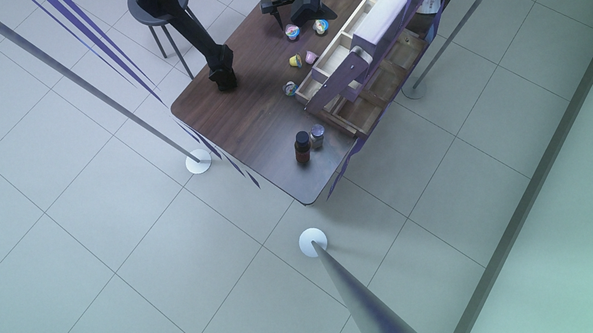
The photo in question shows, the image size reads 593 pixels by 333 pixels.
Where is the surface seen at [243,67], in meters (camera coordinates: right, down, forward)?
(-0.191, -0.358, 0.965)

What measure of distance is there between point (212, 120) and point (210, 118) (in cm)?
1.1

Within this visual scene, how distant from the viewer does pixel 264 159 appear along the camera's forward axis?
87.8cm

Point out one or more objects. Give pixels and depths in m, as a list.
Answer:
- stool (142, 18): 1.375 m

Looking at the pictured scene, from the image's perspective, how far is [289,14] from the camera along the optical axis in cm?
101.4

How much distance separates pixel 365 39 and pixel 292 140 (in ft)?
1.45

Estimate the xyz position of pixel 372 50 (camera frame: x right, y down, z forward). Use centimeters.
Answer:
(14.4, -22.3, 51.2)

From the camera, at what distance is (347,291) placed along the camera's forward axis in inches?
8.19

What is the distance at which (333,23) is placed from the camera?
39.25 inches

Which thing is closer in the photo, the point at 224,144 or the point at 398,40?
the point at 224,144

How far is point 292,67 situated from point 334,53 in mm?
243

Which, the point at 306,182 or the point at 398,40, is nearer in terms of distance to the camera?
the point at 306,182

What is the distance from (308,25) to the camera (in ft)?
3.28

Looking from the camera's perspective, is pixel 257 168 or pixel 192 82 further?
pixel 192 82

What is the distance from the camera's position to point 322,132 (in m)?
0.78

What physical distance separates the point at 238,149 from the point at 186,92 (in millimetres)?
288

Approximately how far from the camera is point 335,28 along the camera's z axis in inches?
39.04

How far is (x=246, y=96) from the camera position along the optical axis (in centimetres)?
93.6
